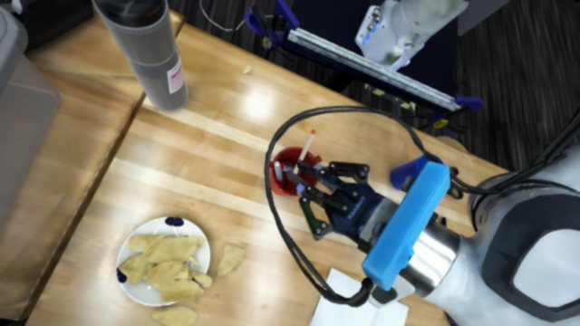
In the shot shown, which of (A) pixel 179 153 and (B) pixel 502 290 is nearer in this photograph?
(B) pixel 502 290

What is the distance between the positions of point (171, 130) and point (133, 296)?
0.283 meters

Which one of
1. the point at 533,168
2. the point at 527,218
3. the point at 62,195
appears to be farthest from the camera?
the point at 62,195

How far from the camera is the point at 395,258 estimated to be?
0.204m

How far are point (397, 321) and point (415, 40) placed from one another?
0.648 meters

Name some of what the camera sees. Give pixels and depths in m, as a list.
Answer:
- loose yellow chip (230, 253): 0.441 m
- white plate (152, 296): 0.381 m
- grey water bottle (162, 70): 0.337 m
- potato chip (165, 245): 0.397 m

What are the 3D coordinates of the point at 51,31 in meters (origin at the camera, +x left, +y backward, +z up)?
(0.414, -0.414, 0.229)

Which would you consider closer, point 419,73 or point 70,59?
point 70,59

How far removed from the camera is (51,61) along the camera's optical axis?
16.58 inches

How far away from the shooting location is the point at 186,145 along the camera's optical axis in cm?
45.9

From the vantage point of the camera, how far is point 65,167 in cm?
39.6

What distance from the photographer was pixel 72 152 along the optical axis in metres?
0.403

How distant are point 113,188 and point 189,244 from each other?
162mm

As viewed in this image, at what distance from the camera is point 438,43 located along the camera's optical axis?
0.797 m

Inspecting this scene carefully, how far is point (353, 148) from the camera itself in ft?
1.865

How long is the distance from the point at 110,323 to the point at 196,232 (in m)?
0.180

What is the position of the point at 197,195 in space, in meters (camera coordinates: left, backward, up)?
(0.174, -0.446, -0.060)

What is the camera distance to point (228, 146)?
0.482 m
